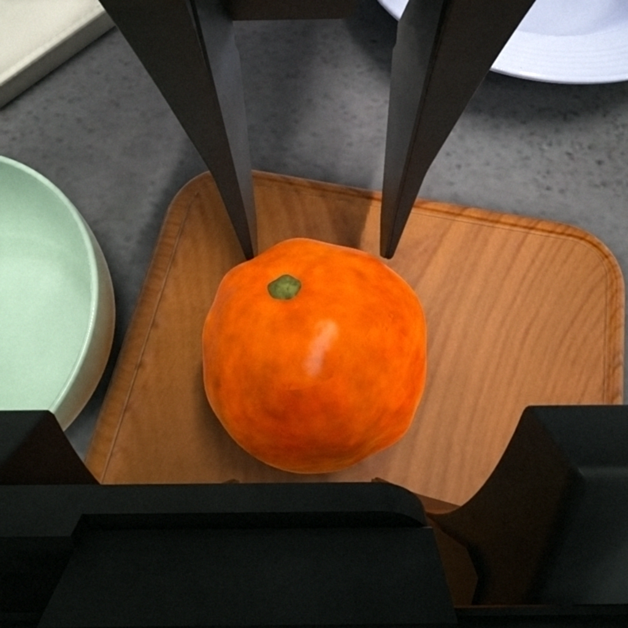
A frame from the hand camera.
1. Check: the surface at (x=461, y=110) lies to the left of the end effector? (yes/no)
no
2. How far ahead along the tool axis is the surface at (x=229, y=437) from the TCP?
roughly 30 millimetres
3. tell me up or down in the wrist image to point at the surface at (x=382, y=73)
up
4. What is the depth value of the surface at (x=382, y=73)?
roughly 255 millimetres
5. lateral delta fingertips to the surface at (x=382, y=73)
43 millimetres right
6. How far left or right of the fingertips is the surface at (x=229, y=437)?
31 millimetres left
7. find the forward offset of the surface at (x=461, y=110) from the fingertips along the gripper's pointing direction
roughly 15 millimetres
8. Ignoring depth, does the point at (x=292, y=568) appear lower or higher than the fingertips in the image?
lower
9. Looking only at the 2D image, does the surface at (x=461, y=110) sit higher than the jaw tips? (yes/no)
yes
